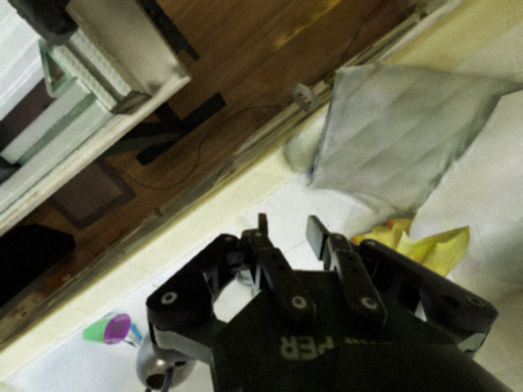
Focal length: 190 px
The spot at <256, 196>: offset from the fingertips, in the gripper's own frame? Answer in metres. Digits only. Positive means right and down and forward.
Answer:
(-0.025, 0.017, 0.131)
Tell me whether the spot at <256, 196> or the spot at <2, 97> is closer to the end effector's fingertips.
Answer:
spot at <256, 196>
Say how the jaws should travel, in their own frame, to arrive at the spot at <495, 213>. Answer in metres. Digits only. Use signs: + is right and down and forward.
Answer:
(0.366, 0.048, 0.121)
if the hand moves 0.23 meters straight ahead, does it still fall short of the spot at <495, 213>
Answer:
no
